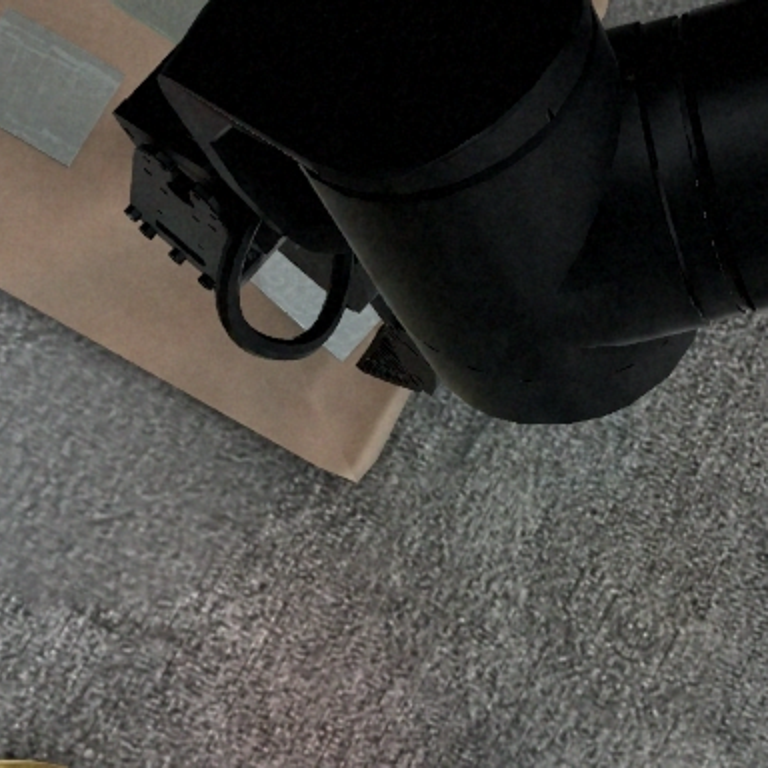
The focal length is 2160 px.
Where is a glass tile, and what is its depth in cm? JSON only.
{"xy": [31, 95], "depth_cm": 85.9}
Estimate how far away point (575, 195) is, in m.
0.490
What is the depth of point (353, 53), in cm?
48.9
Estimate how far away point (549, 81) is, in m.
0.464
